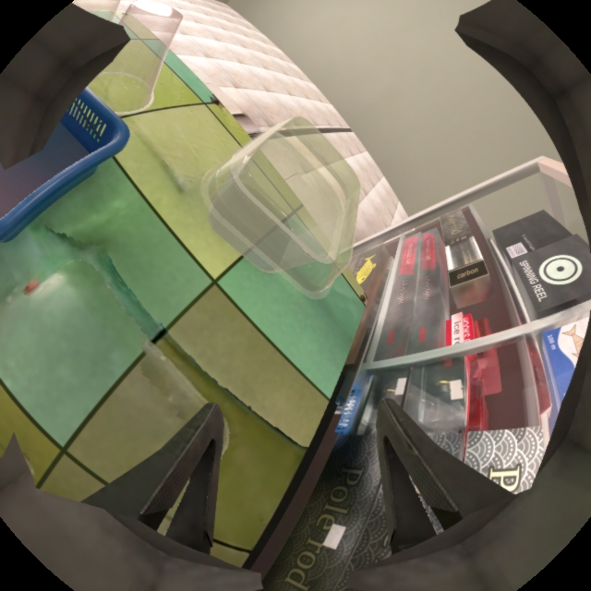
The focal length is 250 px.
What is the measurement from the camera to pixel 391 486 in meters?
0.071

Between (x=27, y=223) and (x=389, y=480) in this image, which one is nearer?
(x=389, y=480)

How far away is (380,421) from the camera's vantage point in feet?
0.294

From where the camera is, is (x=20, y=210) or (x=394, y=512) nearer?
(x=394, y=512)

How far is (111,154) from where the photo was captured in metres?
0.142

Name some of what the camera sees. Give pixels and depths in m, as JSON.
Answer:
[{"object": "rectangular clear container", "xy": [301, 217], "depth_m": 0.175}]

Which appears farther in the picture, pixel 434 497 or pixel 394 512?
pixel 394 512

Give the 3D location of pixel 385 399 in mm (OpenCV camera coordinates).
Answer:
(36, 41, 91)

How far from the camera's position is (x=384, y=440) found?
83 millimetres

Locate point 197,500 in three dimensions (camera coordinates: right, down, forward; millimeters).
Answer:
(-37, 76, 68)

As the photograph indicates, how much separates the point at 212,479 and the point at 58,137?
1.006ft

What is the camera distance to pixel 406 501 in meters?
0.066

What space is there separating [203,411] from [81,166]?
18.5 centimetres

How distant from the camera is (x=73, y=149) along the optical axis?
5.81 inches

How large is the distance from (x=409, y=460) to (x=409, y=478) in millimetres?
25

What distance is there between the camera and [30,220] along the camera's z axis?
0.374ft

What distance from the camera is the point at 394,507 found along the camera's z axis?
2.57 inches

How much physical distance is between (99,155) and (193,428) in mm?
198
